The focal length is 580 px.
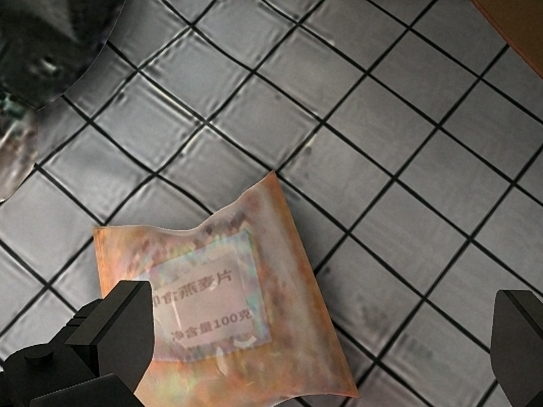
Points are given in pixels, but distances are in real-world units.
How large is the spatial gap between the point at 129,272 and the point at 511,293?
0.160 metres

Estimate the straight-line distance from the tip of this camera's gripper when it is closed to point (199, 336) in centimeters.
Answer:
8.5

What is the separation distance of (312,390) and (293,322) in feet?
0.104

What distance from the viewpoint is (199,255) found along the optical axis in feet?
0.775

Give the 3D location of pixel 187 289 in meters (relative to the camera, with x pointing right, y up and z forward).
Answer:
(-0.033, -0.034, 0.229)

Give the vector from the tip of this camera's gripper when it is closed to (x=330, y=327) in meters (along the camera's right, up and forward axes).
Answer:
(0.014, -0.028, 0.110)

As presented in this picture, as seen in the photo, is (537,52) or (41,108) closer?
(537,52)

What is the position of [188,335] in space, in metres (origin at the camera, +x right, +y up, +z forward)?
(-0.032, -0.051, 0.224)

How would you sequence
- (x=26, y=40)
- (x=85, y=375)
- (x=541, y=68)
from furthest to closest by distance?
1. (x=26, y=40)
2. (x=541, y=68)
3. (x=85, y=375)

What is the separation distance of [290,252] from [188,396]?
7.7 centimetres

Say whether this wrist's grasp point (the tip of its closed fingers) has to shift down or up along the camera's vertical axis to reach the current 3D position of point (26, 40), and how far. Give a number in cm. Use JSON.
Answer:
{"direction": "up", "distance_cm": 10.8}

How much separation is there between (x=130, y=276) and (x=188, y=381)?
50 mm

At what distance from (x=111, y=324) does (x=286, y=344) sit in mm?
121

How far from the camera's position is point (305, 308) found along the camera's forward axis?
0.254 meters

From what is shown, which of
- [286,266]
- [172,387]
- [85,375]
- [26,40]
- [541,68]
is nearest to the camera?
[85,375]

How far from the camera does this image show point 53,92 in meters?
0.296

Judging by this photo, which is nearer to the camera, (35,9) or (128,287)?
(128,287)

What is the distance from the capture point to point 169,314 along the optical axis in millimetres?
227

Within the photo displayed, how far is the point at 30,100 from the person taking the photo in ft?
0.957

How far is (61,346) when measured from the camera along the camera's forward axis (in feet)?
0.357

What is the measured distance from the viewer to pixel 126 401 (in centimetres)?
8.2

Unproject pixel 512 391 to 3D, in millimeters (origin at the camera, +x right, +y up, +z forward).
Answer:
(53, -42, 129)

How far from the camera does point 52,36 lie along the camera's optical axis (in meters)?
0.290

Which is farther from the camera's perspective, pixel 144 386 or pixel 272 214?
pixel 272 214

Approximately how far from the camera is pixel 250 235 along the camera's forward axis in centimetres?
24.1

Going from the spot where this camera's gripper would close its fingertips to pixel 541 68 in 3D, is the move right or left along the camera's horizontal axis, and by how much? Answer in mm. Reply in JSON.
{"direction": "right", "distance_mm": 52}

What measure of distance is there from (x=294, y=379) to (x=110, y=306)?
4.91 inches
